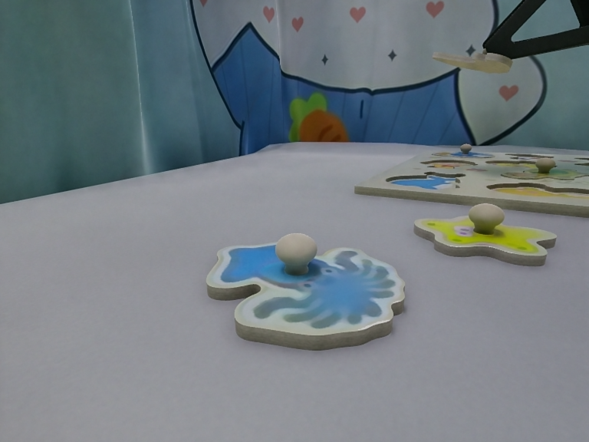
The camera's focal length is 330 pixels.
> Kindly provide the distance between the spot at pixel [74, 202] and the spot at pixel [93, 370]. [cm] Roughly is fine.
18 cm.
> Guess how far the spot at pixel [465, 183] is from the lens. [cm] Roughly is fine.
23 cm.
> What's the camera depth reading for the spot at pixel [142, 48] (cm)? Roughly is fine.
34 cm.
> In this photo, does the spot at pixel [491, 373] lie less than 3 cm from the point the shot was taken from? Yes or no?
No.
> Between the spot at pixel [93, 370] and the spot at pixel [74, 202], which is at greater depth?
The spot at pixel [74, 202].
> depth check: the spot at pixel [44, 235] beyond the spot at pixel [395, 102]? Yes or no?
No.
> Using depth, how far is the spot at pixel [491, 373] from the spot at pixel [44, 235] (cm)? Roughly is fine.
18 cm.
